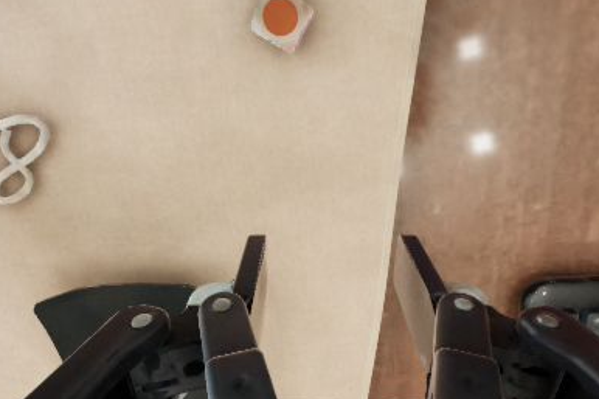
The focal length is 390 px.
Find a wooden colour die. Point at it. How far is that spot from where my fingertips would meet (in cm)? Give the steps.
Where the fingertips would meet: at (331, 253), depth ≈ 14.9 cm
Wooden colour die: at (278, 14), depth ≈ 16.4 cm
Forward = object depth − fingertip depth = 16.4 − 14.9 = 1.5 cm
Right of the fingertips ≈ -2.1 cm
Down from the fingertips ≈ -9.8 cm
Straight-line distance = √(forward² + right² + down²) = √(1.5² + (-2.1)² + (-9.8)²) = 10.1 cm
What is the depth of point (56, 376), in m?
0.079
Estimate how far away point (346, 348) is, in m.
0.243
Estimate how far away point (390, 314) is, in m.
0.243
